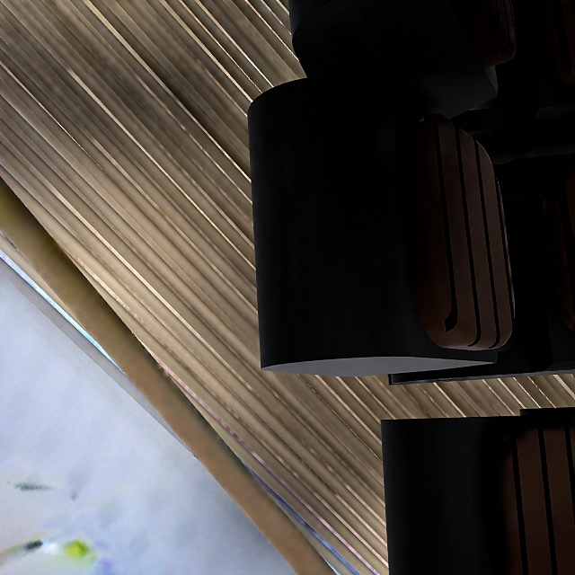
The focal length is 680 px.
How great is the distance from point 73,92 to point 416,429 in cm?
13.0

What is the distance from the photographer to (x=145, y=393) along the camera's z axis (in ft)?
0.19

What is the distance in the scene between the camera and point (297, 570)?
0.06 metres

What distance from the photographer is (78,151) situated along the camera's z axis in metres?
0.16

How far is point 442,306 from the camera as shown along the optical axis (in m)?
0.05

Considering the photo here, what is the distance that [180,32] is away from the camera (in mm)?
168

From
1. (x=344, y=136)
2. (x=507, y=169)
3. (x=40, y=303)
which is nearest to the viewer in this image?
(x=344, y=136)

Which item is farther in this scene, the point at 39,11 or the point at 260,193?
the point at 39,11

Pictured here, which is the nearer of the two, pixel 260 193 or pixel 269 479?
pixel 260 193

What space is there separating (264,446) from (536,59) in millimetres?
121

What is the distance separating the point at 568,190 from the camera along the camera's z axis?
62 mm

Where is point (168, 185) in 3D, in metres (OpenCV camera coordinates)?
(-0.029, -0.025, 0.164)

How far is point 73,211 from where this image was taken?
16.1 centimetres

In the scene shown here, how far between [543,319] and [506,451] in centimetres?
1.3

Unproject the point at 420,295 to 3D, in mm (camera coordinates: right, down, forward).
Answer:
(9, 1, 46)

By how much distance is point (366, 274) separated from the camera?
0.145ft
